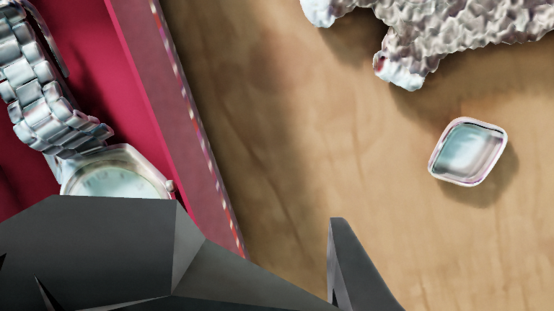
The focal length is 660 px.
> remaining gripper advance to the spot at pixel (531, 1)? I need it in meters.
0.048 meters forward.
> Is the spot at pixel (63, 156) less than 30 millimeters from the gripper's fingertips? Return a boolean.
False
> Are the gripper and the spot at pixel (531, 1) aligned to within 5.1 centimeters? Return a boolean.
False
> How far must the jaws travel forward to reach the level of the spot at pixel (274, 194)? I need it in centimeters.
Still 4.7 centimeters.
